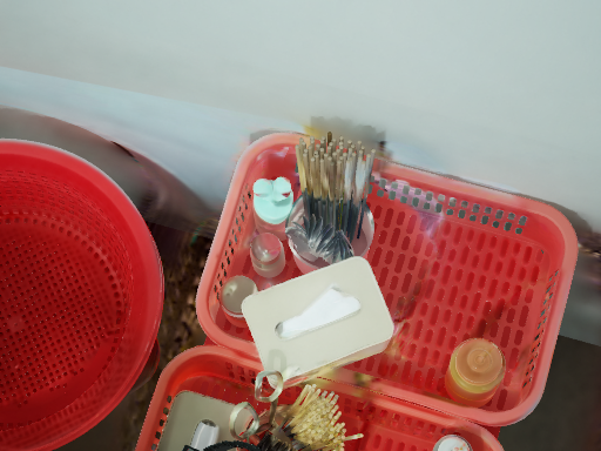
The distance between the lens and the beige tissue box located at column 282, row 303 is 1.87 metres.
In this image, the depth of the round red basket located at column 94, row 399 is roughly 2.05 metres.
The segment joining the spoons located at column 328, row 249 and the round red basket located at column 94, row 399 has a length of 0.41 metres.
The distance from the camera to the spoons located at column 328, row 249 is 1.90 metres.
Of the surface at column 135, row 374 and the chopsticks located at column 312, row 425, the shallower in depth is the chopsticks located at column 312, row 425.
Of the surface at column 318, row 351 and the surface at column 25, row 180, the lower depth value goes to the surface at column 318, row 351.
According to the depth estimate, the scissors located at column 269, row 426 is 1.87 metres from the camera.
